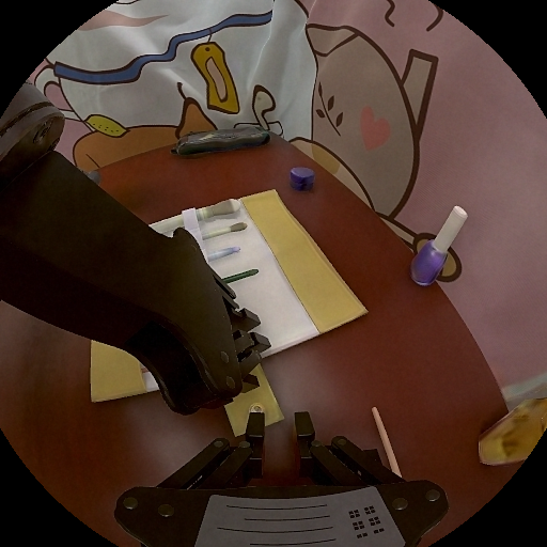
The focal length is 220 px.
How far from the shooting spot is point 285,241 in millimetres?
203

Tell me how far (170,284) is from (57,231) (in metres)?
0.042

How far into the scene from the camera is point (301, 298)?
6.50 inches

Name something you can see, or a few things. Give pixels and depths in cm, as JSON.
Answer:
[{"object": "dark translucent pouch", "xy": [197, 138], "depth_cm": 39.5}, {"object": "large powder brush", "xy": [233, 204], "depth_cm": 22.8}, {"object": "purple nail polish bottle", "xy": [428, 256], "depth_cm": 16.0}, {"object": "slim makeup brush", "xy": [217, 233], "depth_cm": 20.7}]

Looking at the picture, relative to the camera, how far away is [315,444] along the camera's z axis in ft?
0.214

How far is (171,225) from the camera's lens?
8.33 inches

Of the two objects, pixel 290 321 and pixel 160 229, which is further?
pixel 160 229

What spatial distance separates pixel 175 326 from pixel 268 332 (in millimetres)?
95

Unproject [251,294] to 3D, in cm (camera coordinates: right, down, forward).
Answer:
(-1.7, 1.6, 16.8)

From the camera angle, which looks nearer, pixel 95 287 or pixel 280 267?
pixel 95 287

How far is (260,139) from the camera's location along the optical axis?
387mm

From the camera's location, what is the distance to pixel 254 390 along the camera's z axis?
0.120 m

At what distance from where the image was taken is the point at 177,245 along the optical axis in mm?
91

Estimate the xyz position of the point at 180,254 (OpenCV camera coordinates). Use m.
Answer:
(-0.041, -0.008, 0.088)

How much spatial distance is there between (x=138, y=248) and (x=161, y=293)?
18mm

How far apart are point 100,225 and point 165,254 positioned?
30 mm

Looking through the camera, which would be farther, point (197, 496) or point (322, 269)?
point (322, 269)

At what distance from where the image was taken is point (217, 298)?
0.321ft
